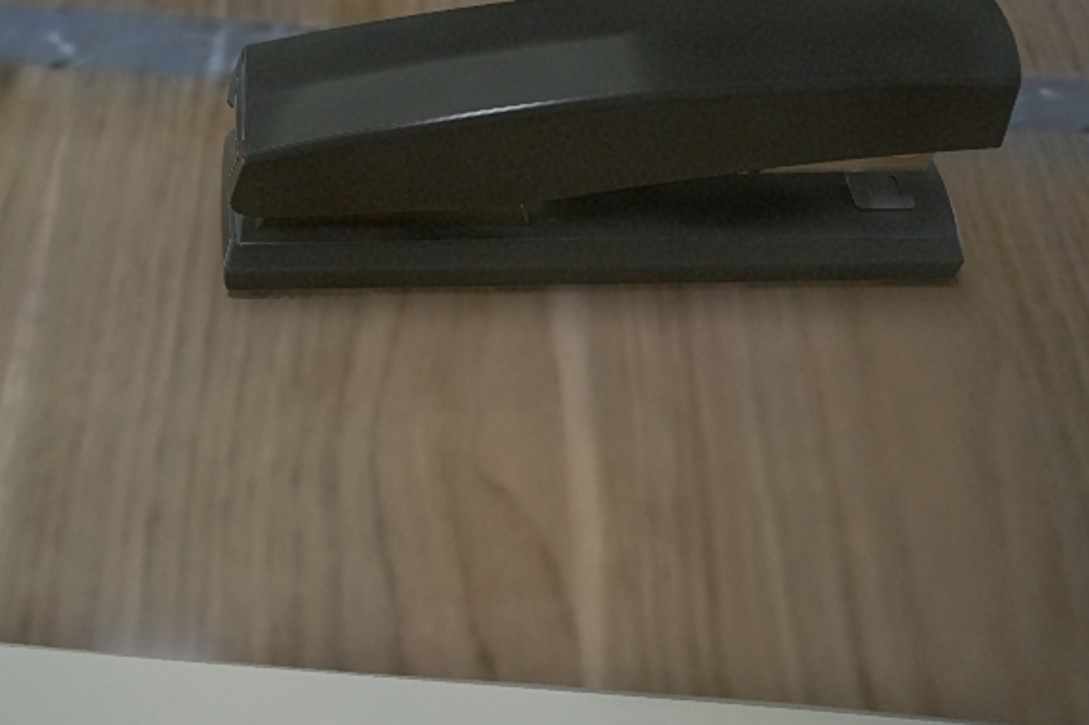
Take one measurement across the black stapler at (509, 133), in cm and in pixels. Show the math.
Physical size ≈ 14.6 cm
Opposite edges: (223, 138), (1007, 126)
Apparent size = √((1007 - 223)² + (138 - 126)²) = 784 px
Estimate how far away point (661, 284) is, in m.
0.270
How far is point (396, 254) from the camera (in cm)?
25.6
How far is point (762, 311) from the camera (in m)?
0.269
